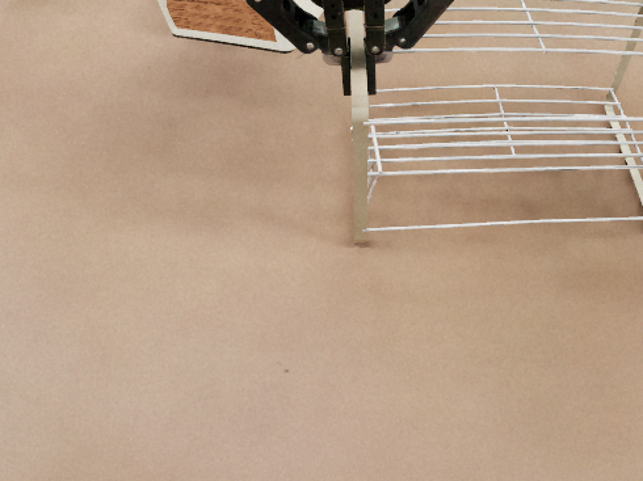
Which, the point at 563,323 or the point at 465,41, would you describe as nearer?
the point at 563,323

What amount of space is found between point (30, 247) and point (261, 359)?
295mm

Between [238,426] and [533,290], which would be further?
[533,290]

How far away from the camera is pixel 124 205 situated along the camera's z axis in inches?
20.59

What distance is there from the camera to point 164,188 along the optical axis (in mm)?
529

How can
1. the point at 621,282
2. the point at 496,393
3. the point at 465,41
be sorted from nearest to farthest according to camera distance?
the point at 496,393, the point at 621,282, the point at 465,41

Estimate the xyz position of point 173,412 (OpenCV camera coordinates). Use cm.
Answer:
(-12.0, 14.4, 40.3)

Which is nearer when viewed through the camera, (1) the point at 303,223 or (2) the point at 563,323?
(2) the point at 563,323

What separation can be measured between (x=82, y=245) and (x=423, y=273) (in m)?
0.342

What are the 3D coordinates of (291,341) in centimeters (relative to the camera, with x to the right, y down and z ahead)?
(-2.4, 8.5, 42.8)

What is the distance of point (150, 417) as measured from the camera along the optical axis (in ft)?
1.317

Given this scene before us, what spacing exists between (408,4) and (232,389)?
32.0cm

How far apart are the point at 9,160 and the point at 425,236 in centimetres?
52.3

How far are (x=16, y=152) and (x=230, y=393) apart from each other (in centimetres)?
44.3

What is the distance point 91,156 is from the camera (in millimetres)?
568

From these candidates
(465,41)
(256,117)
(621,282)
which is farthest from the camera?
(465,41)

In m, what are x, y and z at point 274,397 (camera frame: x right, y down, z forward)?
(-0.036, 0.127, 0.403)

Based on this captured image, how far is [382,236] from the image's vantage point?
47.2 cm

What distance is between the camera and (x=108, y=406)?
408 mm

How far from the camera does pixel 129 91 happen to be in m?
0.623

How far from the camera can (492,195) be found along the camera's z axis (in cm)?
48.3

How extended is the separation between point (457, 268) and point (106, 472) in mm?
347

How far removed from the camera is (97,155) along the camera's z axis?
56.7cm
